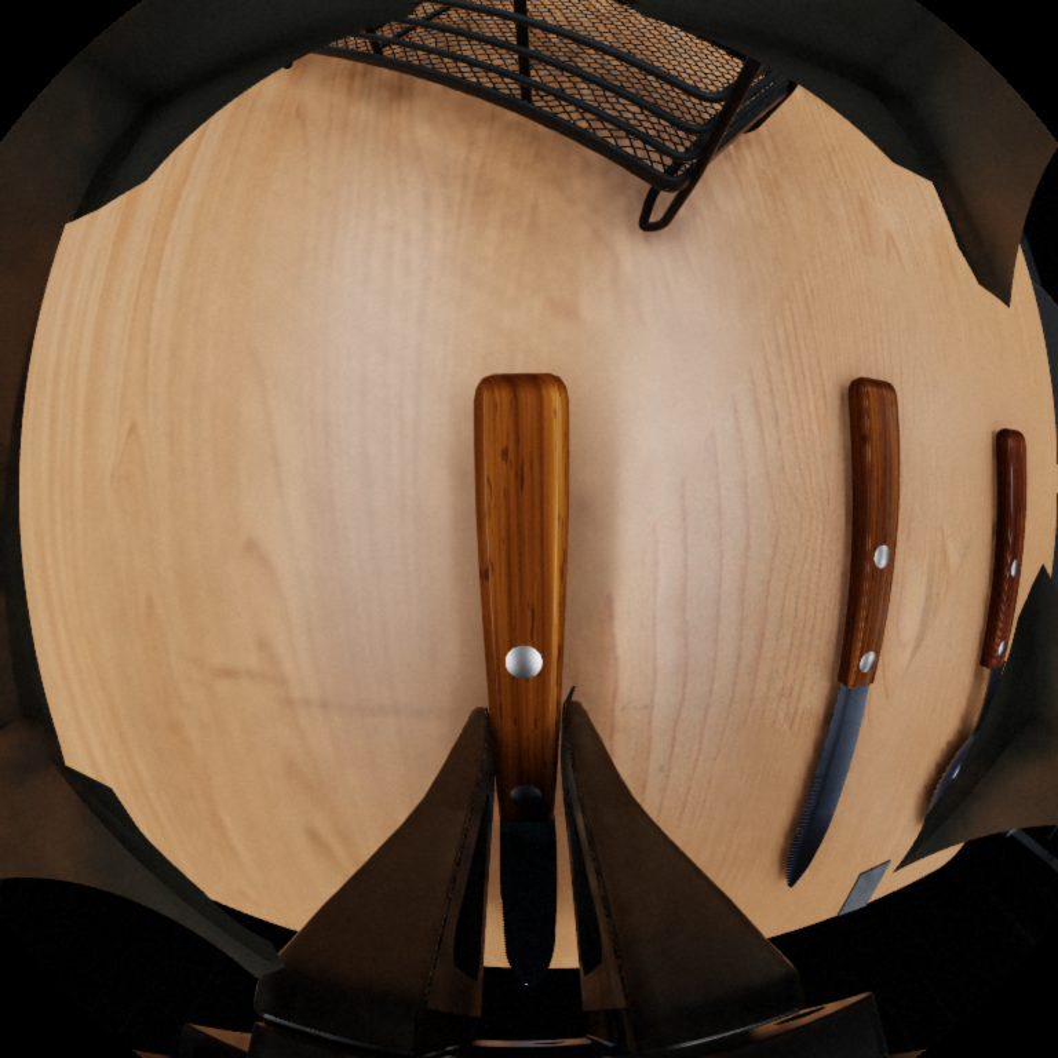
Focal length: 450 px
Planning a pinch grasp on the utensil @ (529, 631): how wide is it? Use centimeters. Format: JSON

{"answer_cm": 1.5}

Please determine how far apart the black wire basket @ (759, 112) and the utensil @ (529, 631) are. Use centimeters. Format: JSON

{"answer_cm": 14.9}

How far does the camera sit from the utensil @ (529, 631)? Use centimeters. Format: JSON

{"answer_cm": 8.5}

